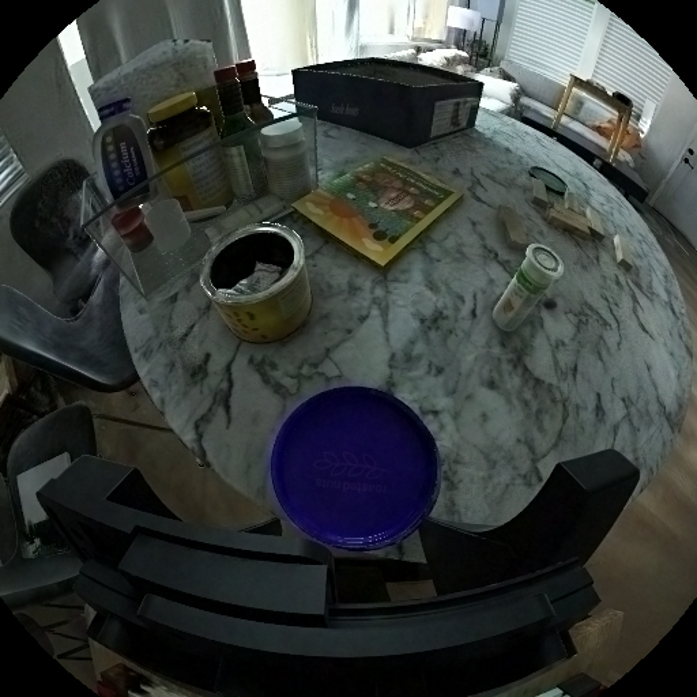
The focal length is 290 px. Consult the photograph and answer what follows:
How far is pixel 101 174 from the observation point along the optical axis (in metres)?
0.20

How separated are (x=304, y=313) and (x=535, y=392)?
0.22 metres

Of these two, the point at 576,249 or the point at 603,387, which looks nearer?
the point at 603,387

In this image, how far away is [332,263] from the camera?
289 mm

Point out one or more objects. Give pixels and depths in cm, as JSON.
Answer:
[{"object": "book", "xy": [376, 221], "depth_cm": 30.5}, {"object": "blue disc", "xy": [354, 479], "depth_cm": 13.9}, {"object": "chair", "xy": [59, 432], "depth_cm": 46.6}, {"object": "dark grey storage box", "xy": [415, 113], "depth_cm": 35.3}]

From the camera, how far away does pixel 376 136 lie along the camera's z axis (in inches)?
17.18

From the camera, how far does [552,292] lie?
277 mm

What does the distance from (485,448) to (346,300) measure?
0.577ft

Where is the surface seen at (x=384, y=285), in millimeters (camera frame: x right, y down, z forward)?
(34, -60, 276)

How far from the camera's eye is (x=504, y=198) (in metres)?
0.36

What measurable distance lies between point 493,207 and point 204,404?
41.9cm

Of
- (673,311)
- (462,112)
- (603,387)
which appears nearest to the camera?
(603,387)

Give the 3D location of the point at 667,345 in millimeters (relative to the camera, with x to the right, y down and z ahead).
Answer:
(462, -5, 245)

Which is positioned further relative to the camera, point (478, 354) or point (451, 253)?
point (451, 253)

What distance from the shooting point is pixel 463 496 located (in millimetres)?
190

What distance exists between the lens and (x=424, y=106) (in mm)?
351

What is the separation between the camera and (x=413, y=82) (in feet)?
1.63
